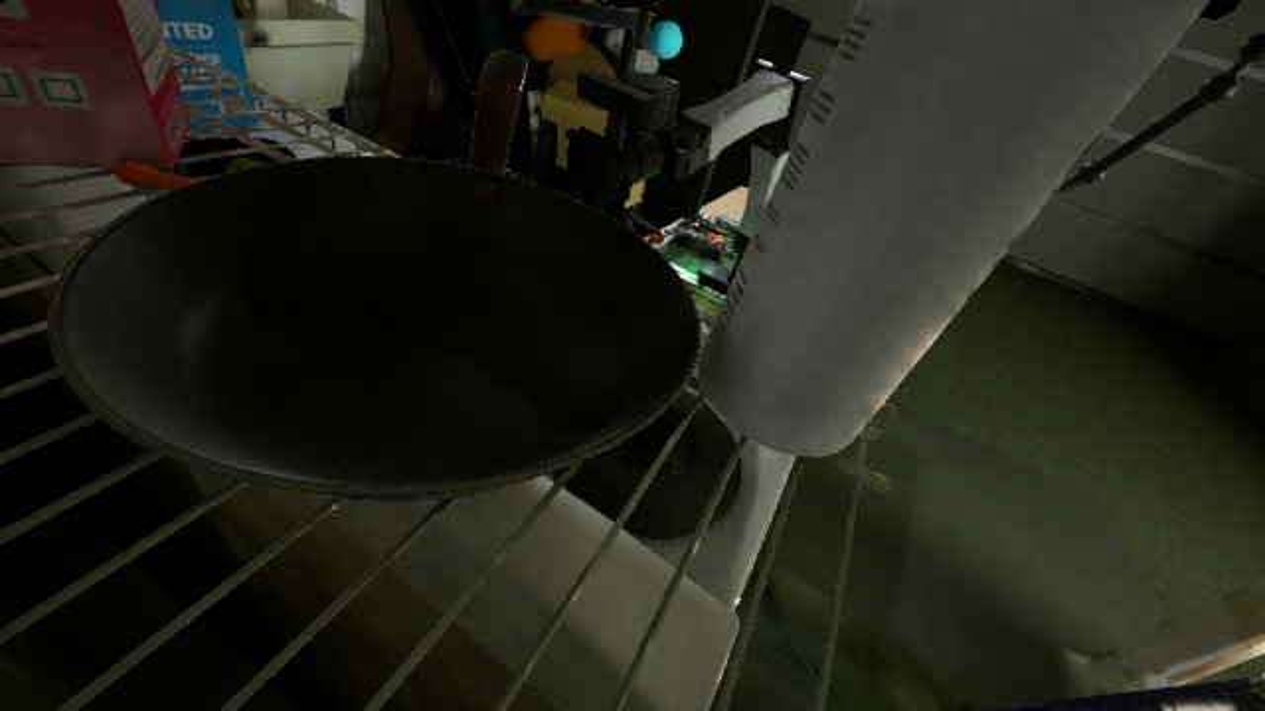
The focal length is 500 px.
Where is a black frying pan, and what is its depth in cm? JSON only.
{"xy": [275, 336], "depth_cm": 19.0}
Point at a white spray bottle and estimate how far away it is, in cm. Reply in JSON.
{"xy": [862, 281], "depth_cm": 15.8}
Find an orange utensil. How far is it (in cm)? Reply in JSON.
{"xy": [125, 174], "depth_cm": 23.4}
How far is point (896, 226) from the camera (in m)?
0.15
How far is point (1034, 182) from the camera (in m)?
0.14
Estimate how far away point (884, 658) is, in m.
1.41
